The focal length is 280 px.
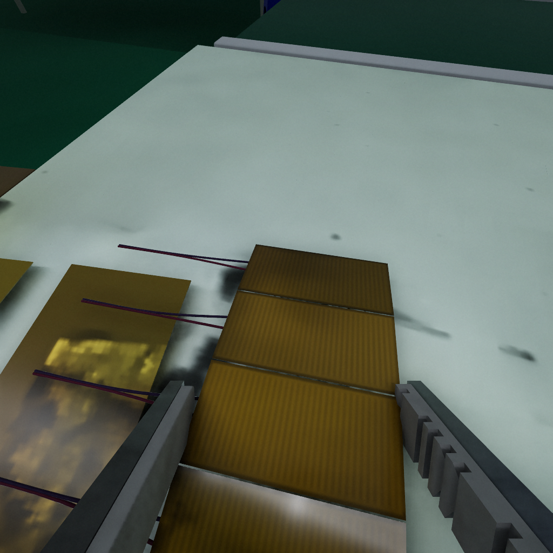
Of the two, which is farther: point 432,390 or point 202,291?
point 202,291

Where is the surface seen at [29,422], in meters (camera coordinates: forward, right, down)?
(0.086, -0.076, 0.045)

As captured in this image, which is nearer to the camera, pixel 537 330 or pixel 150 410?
pixel 150 410

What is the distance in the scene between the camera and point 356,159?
176 millimetres

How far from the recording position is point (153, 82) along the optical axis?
239 millimetres

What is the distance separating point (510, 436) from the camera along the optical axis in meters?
0.090

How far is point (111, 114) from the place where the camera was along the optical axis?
20.8 cm

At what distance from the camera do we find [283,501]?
0.200 ft

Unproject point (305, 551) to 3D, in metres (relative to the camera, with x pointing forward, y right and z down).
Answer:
(0.057, 0.006, 0.056)

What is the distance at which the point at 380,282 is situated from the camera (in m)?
0.099

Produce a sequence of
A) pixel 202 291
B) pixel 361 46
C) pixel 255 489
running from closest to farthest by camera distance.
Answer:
pixel 255 489
pixel 202 291
pixel 361 46

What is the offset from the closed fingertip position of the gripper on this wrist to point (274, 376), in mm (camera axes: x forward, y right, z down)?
(1, -6, -7)

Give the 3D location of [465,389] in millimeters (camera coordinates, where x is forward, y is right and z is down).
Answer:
(98, 66, 40)

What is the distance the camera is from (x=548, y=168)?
0.169 m

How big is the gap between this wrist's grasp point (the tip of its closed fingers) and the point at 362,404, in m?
0.017

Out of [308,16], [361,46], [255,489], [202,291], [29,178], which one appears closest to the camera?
[255,489]

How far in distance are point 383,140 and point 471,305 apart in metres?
0.125

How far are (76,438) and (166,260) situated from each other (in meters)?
0.074

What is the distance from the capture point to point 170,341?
0.109 m

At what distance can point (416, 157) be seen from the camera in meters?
0.176

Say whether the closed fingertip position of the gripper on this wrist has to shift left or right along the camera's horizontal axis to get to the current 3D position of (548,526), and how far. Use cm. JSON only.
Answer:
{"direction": "right", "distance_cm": 3.3}

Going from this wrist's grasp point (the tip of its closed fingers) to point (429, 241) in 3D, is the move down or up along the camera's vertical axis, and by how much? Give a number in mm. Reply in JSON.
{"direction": "up", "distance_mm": 51}

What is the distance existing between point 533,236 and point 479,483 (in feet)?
0.471

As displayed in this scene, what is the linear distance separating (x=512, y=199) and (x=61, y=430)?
0.226 metres

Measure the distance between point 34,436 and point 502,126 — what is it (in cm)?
30.0

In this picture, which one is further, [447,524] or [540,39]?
[540,39]

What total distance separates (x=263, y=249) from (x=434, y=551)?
103 mm
